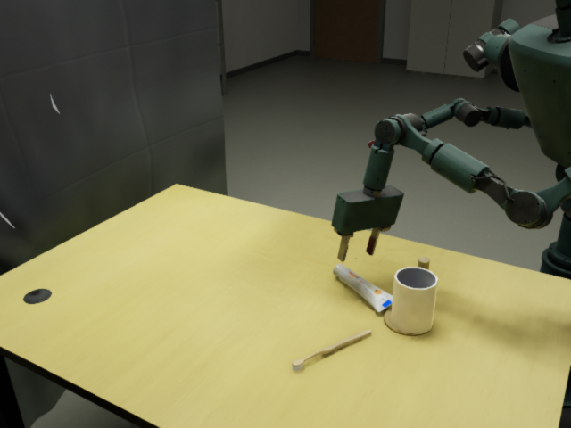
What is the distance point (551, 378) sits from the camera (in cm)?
100.3

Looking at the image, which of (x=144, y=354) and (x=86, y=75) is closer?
(x=144, y=354)

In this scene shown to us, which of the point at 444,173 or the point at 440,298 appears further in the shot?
the point at 440,298

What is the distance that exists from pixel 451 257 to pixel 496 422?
530 millimetres

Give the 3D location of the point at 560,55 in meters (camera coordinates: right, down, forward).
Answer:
(0.565, -0.325, 1.158)

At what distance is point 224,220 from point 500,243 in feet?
6.267

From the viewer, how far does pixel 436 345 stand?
1088 millimetres

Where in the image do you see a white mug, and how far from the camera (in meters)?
(416, 316), 1.094 meters

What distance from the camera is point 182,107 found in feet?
7.311

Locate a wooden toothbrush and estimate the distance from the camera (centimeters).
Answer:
(300, 364), 102.4 centimeters

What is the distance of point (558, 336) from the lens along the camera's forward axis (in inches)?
43.61

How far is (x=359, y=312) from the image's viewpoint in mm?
1187

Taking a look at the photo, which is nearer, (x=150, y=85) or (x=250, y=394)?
(x=250, y=394)

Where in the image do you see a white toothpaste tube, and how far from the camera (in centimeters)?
(376, 294), 119.6 centimeters

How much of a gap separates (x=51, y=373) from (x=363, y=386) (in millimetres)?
569

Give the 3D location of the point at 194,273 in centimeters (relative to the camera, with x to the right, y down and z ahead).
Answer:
(-21.6, 14.0, 133.5)

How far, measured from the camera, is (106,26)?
1864 mm

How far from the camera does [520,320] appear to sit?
1.155 metres

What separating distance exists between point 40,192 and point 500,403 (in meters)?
1.387

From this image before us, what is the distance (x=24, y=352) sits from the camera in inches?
42.70
